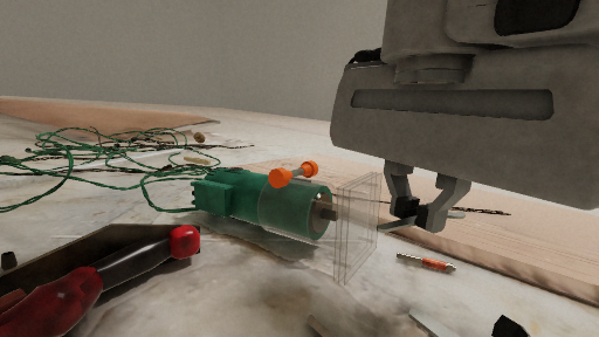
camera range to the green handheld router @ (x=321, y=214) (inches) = 10.8
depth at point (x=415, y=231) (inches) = 13.9
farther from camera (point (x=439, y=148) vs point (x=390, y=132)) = point (x=390, y=132)
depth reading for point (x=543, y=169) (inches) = 5.5
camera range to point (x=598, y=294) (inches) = 10.1
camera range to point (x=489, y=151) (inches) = 6.2
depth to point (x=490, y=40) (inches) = 5.6
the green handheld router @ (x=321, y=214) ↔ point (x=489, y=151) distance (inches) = 6.1
